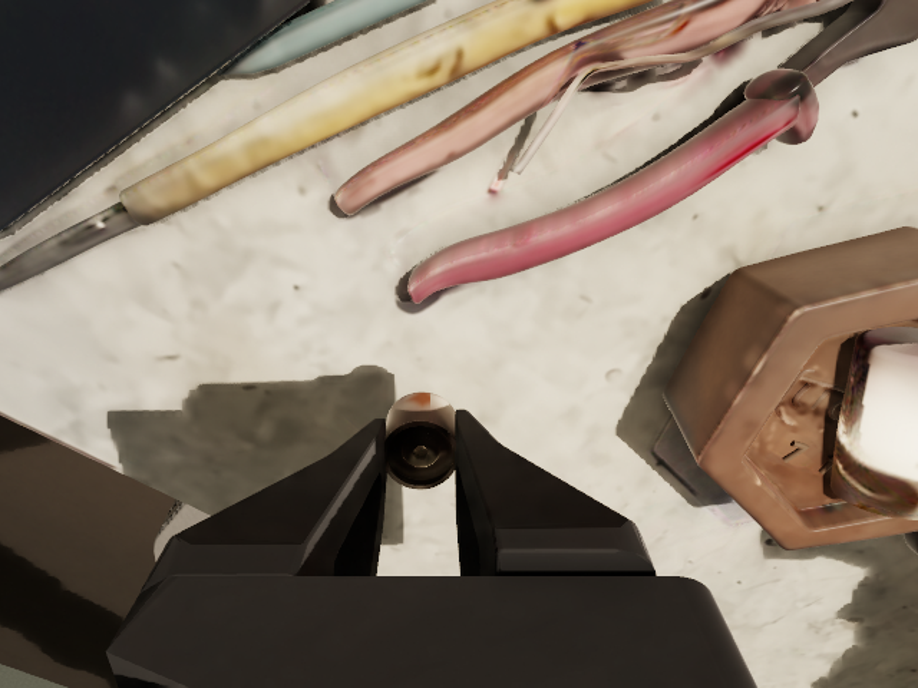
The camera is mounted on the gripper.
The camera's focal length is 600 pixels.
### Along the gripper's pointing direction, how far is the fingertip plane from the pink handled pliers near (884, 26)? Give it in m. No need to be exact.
0.04 meters

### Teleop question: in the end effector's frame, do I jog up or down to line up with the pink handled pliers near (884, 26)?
up

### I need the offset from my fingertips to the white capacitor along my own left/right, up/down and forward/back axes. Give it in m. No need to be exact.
0.14 meters to the right, 0.02 meters down, 0.02 meters forward

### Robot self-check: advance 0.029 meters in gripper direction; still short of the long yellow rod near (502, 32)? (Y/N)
Y

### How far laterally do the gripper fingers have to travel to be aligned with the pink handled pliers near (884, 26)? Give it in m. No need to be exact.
0.11 meters to the right

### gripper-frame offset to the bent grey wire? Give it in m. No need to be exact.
0.08 meters to the right, 0.09 meters up, 0.02 meters forward

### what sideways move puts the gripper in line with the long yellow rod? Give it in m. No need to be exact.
0.02 meters to the right

